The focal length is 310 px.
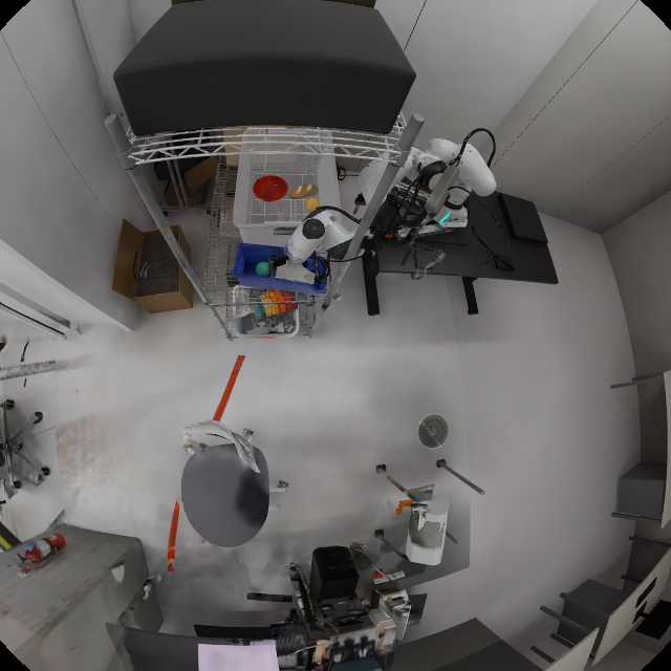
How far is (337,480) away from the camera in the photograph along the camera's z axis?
70.04 inches

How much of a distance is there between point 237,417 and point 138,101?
1696mm

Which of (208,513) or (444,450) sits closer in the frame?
(208,513)

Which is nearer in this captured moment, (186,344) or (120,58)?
(120,58)

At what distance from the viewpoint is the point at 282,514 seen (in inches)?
65.66

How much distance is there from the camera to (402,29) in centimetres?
109.0

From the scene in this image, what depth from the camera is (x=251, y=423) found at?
176.7cm

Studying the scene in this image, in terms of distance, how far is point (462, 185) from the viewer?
1144 millimetres

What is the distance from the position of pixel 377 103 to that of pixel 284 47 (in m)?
0.177

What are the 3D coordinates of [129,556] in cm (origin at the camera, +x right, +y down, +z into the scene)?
(-120.2, 128.8, 121.8)

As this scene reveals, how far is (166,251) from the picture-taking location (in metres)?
1.647

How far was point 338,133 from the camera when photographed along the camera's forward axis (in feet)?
6.323

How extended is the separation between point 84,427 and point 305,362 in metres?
1.577

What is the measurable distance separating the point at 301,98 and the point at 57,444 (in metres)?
2.401

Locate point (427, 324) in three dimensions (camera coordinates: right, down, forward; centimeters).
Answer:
(64.6, -7.7, 213.5)

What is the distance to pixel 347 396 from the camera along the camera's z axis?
191.4 centimetres

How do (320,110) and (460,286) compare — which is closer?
(320,110)
